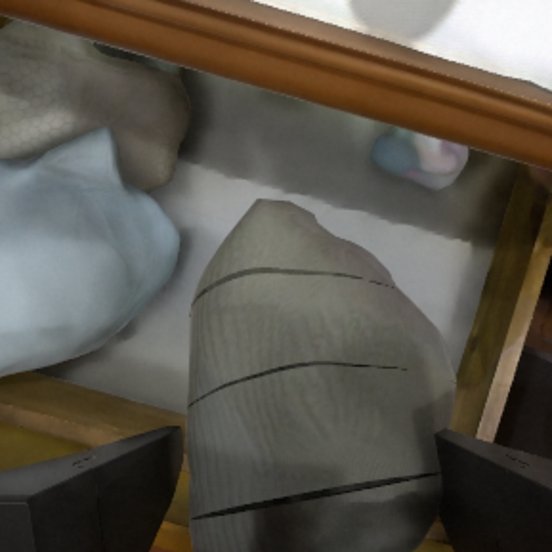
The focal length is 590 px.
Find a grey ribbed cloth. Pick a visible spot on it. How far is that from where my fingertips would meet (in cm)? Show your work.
Where the fingertips would meet: pixel (309, 438), depth ≈ 16.3 cm
Grey ribbed cloth: pixel (316, 428), depth ≈ 12.3 cm
Ahead = object depth - fingertip depth = 12.3 - 16.3 = -4.0 cm
Right of the fingertips ≈ 0.1 cm
Down from the fingertips ≈ -1.1 cm
Straight-line distance = √(ahead² + right² + down²) = √((-4.0)² + 0.1² + (-1.1)²) = 4.1 cm
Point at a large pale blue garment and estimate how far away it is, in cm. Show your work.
Position in the image: (71, 281)
Edges: (6, 158), (62, 360)
Span in pixels = √((62 - 6)² + (360 - 158)²) = 210 px
Actual span ≈ 11.5 cm
Depth = focal length × actual span / span in pixels = 590 × 11.5 / 210 = 32.3 cm
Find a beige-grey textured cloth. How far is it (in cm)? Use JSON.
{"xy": [33, 98], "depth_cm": 33.1}
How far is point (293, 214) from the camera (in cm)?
15.8
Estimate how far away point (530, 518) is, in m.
0.100
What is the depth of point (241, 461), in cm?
13.1
